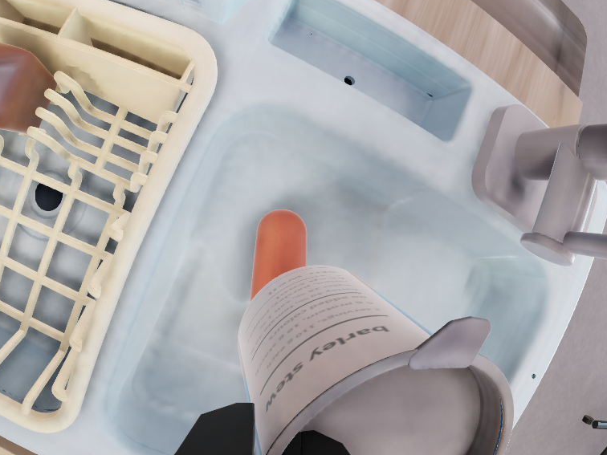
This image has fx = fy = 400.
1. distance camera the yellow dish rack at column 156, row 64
170 mm
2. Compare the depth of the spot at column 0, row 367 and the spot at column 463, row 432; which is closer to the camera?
the spot at column 463, row 432
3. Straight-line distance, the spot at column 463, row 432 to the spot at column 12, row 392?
190 mm
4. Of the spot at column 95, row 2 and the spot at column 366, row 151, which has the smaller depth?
the spot at column 95, row 2
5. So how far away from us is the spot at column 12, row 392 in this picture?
142 mm
